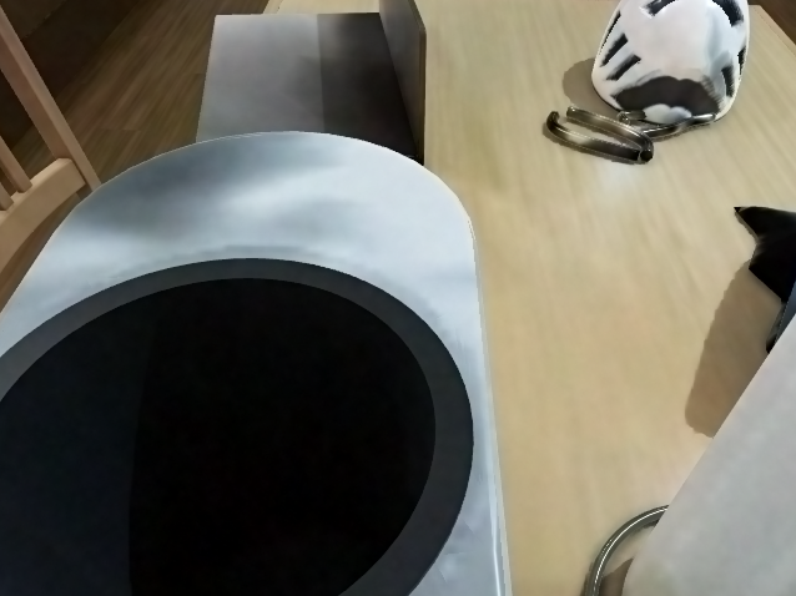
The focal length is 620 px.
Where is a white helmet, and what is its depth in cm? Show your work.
Pixel: (670, 8)
Edge pixels: (609, 22), (744, 63)
Apparent size = √((744 − 609)² + (63 − 22)²) = 141 px
Actual size ≈ 16.5 cm
Depth = focal length × actual size / apparent size = 620 × 16.5 / 141 = 72.6 cm
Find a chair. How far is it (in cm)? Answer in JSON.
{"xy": [76, 171], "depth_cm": 101.7}
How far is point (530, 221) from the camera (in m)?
0.592
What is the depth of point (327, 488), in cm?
26.6
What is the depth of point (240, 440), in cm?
23.7
